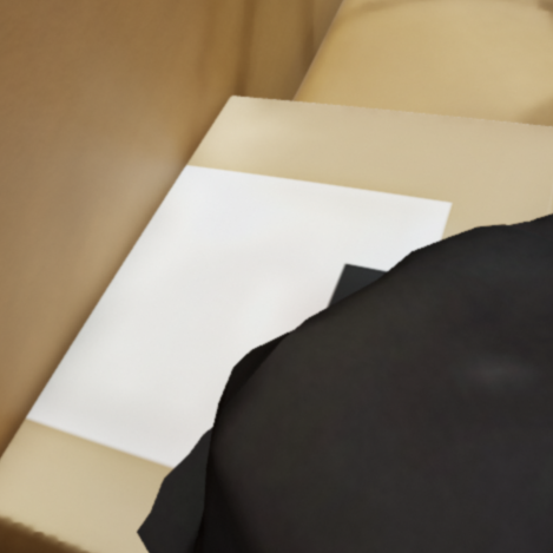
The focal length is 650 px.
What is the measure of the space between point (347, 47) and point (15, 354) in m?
0.283

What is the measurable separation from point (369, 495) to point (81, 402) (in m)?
0.145

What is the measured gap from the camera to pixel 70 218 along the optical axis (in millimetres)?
230

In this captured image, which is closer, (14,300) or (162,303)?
(14,300)

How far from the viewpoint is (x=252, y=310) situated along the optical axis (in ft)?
0.809

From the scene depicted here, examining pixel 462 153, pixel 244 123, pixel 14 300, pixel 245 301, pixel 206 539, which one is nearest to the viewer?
pixel 206 539

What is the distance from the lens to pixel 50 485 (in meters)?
0.223

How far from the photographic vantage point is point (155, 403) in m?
0.232

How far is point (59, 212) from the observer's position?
0.223 metres

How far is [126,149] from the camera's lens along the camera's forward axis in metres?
0.251

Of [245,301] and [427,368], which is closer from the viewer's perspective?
[427,368]

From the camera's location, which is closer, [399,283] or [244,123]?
[399,283]

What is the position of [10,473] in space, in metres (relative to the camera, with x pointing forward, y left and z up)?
(0.228, 0.089, -0.066)

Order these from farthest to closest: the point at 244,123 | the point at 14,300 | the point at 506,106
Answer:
the point at 506,106
the point at 244,123
the point at 14,300

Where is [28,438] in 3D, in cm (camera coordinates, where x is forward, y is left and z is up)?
(23.5, 8.6, -5.6)

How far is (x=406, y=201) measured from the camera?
0.263 m

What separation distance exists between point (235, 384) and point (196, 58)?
0.583 ft

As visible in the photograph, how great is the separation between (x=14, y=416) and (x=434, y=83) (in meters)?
0.292

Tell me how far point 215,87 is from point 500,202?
14.5cm

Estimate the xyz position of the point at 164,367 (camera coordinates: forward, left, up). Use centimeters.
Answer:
(24.0, 4.0, -3.2)

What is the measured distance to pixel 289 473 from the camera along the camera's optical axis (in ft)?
0.418

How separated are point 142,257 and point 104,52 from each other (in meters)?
0.088

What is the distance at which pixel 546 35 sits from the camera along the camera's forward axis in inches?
16.49
